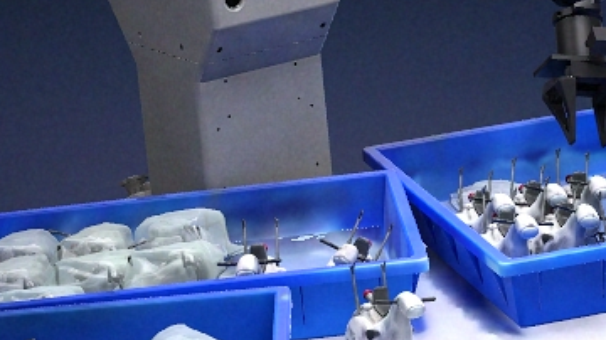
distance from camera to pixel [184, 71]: 396 cm
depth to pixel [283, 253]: 397 cm
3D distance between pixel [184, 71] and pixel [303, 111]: 17 cm
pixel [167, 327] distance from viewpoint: 358 cm
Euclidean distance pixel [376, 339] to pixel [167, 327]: 24 cm
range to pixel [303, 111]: 404 cm
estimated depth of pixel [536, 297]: 362 cm
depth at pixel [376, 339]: 351 cm
